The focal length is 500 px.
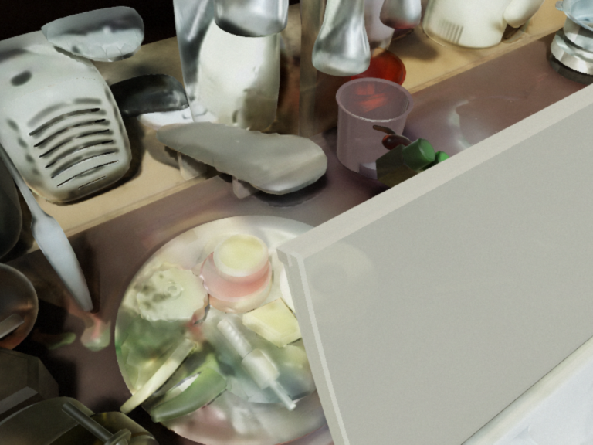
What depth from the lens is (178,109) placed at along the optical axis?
1.897 feet

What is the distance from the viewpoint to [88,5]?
62.3 cm

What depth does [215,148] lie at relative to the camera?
424 mm

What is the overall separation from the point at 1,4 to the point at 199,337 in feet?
1.619

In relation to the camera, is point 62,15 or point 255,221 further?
point 62,15

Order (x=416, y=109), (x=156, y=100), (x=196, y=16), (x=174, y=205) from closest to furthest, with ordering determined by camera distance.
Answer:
(x=174, y=205), (x=196, y=16), (x=416, y=109), (x=156, y=100)

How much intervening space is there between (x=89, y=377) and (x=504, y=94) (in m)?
0.486

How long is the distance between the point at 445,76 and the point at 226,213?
0.401m

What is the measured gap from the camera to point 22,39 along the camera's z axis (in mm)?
470

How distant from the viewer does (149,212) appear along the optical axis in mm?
411

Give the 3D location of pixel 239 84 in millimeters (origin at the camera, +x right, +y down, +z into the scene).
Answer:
(-56, -137, 495)

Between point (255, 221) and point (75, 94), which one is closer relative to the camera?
point (255, 221)

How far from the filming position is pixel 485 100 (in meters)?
0.536

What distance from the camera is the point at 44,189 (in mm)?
445

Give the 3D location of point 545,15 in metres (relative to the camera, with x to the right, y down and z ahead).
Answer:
(0.357, -0.296, 0.716)

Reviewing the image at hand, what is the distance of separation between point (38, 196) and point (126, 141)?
0.107m

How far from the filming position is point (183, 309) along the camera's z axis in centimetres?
32.0
